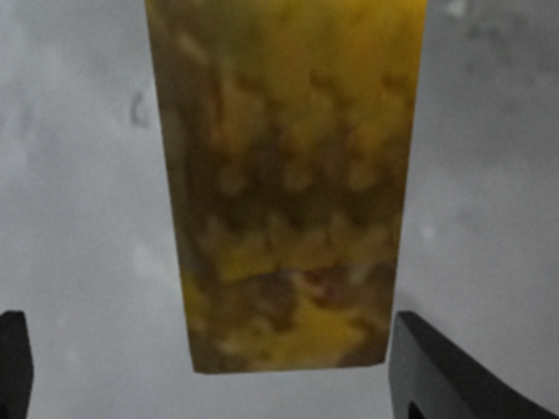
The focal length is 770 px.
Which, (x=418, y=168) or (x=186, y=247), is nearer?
(x=186, y=247)

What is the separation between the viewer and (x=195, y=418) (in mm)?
371

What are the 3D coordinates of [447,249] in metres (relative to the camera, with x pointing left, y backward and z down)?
(-0.064, -0.303, 0.015)

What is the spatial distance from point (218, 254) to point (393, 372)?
0.04 meters

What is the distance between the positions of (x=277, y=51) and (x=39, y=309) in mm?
333

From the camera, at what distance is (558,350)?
282mm

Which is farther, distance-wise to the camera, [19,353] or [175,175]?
[175,175]

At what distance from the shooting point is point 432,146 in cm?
30.5

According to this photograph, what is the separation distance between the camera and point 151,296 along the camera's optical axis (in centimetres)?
38.4

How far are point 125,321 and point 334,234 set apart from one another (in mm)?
270

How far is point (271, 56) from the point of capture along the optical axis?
136mm

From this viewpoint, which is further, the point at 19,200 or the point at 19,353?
the point at 19,200

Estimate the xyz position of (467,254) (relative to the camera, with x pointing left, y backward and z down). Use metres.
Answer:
(-0.071, -0.298, 0.017)

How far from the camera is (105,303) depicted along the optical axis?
1.317ft

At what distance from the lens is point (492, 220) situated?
0.962 feet

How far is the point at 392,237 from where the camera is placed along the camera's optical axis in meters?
0.14

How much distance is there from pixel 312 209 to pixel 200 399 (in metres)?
0.25
